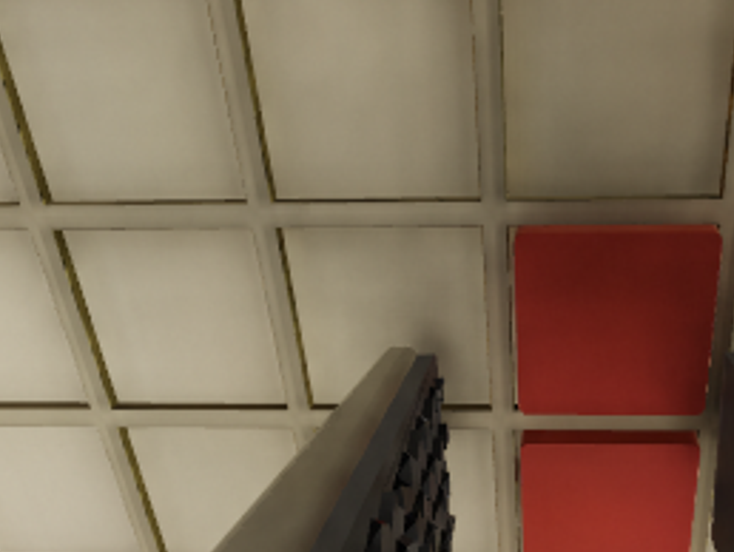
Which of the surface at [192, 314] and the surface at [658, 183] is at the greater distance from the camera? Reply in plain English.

The surface at [192, 314] is the farther one.

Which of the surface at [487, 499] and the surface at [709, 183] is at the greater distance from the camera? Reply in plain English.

The surface at [487, 499] is the farther one.

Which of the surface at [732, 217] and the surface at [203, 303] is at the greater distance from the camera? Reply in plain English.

The surface at [203, 303] is the farther one.

